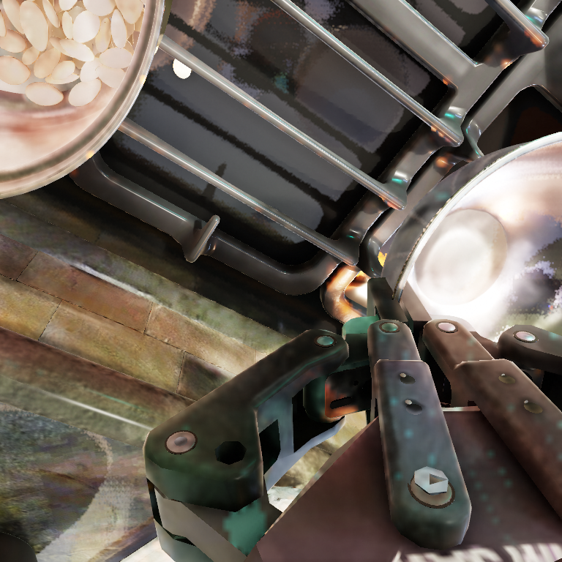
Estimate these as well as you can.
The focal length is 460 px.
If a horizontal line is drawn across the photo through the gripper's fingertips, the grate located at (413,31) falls above it.
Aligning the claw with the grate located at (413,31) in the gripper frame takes 35 millimetres right and 105 millimetres up.
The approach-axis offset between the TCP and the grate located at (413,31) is 149 millimetres.
